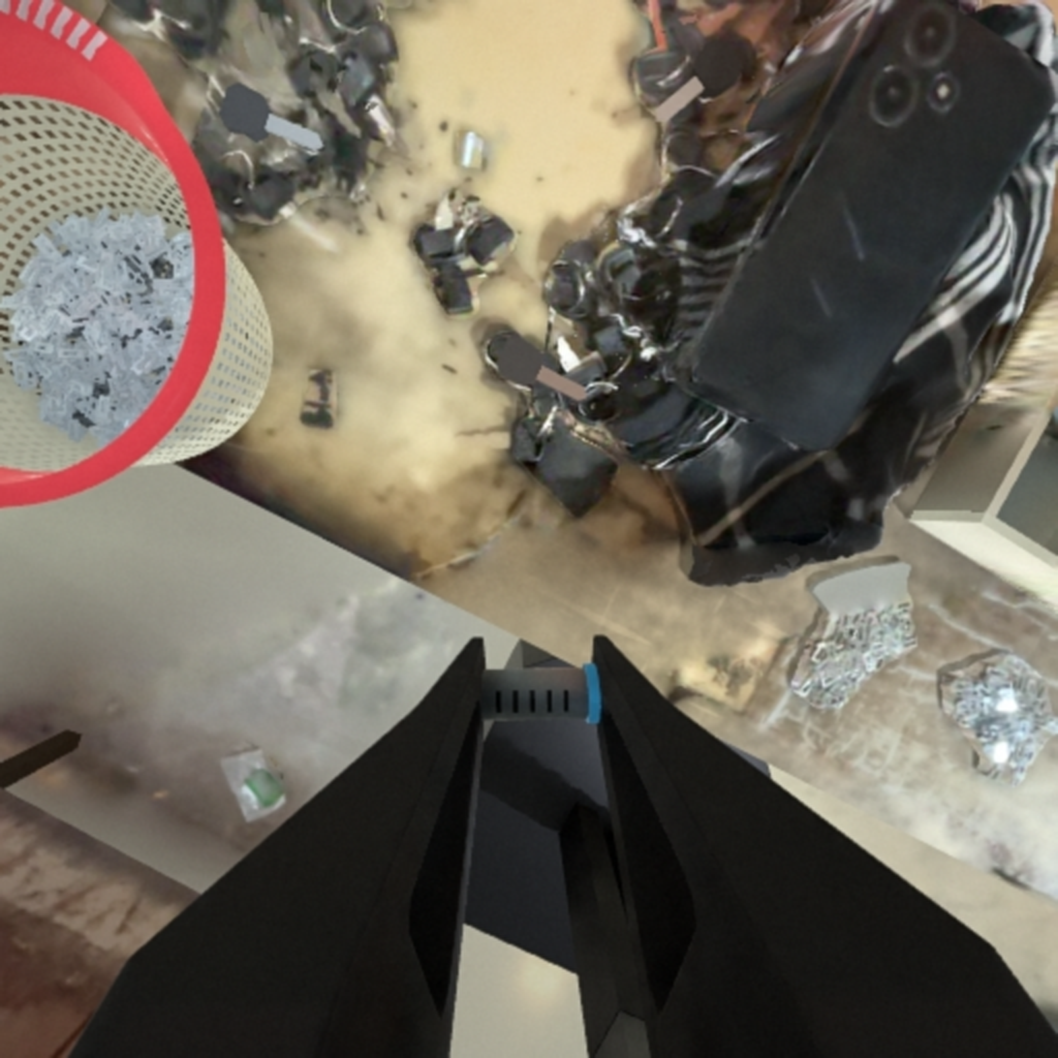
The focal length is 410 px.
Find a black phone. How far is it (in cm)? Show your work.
Location: (943, 118)
Edge pixels: (785, 175), (946, 276)
Size in pixels = sqrt((946 - 785)^2 + (276 - 175)^2) = 190 px
Physical size: about 8.0 cm
Depth = focal length * physical size / size in pixels = 410 * 8.0 / 190 = 17.3 cm
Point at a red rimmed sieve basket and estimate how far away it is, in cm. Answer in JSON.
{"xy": [118, 94], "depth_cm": 12.6}
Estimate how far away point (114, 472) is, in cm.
13.3
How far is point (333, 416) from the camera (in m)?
0.202
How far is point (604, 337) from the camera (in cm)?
20.1
